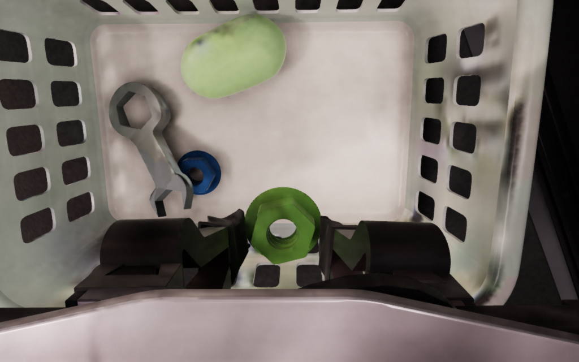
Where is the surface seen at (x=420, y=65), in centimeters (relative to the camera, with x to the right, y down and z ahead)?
(8.7, -7.6, 26.3)

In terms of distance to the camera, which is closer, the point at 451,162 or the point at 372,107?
the point at 451,162

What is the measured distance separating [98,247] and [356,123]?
19.6 centimetres

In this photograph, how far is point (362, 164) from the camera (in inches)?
11.44

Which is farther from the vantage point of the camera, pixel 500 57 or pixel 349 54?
pixel 349 54

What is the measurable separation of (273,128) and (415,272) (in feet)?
0.675

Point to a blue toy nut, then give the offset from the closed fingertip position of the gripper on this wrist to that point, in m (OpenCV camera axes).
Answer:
[188,160], offset (-0.067, -0.036, 0.104)

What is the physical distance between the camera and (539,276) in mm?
312

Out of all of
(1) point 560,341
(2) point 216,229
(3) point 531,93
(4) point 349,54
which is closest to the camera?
(1) point 560,341

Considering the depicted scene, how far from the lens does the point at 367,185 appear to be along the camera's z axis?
0.964 ft

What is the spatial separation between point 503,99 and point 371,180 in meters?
0.123

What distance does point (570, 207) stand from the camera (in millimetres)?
281

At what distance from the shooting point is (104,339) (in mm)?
55

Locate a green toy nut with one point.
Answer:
(268, 201)

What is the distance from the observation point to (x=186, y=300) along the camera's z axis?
5.4 cm

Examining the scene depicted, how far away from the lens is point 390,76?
0.277 metres

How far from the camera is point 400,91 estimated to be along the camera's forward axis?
279mm

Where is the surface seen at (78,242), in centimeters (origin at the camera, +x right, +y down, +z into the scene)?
(-13.8, 4.0, 26.2)

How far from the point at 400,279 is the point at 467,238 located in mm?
171
